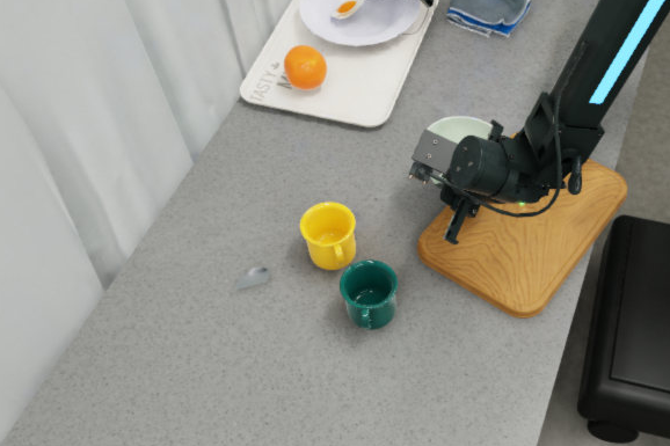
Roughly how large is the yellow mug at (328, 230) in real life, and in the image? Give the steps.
Physical span ≈ 9.8 cm
Opposite edges: (328, 202), (328, 269)
Span in the image = 269 - 202 = 67 px
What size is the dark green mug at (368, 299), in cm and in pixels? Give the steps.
Physical span ≈ 9.9 cm
Opposite edges: (368, 259), (368, 329)
Span in the image = 329 - 259 = 70 px
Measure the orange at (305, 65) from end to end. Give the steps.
Physical span ≈ 7.4 cm
Opposite edges: (305, 45), (305, 90)
Span in the image = 90 - 45 = 45 px
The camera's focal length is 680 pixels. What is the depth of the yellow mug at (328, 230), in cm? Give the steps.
Distance = focal length · physical span / span in the image = 680 · 9.8 / 67 = 99.5 cm
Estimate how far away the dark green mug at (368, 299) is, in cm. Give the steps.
Distance = focal length · physical span / span in the image = 680 · 9.9 / 70 = 96.2 cm
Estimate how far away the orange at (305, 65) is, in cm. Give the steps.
Distance = focal length · physical span / span in the image = 680 · 7.4 / 45 = 111.8 cm
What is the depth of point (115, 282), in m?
1.018
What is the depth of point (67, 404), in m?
0.920
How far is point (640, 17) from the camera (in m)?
0.639
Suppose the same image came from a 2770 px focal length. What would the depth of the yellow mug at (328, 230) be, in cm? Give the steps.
Distance = focal length · physical span / span in the image = 2770 · 9.8 / 67 = 405.2 cm
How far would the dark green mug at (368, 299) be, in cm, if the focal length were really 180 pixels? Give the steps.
Distance = focal length · physical span / span in the image = 180 · 9.9 / 70 = 25.5 cm
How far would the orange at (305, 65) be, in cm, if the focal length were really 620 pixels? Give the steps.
Distance = focal length · physical span / span in the image = 620 · 7.4 / 45 = 102.0 cm
